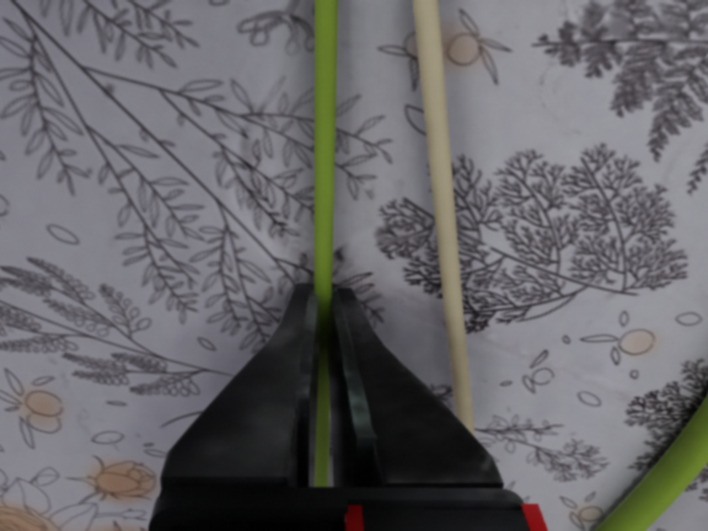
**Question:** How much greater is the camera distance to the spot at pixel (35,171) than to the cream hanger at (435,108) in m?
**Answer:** 0.03 m

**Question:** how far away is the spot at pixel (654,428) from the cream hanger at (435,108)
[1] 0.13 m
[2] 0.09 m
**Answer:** 1

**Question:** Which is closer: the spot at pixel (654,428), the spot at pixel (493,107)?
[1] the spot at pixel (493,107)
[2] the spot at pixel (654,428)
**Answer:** 1

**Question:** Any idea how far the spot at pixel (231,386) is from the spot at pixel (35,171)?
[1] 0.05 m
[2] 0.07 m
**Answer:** 2

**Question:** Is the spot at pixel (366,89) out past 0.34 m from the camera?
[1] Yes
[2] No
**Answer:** 2

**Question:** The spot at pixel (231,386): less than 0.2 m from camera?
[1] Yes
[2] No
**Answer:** 1

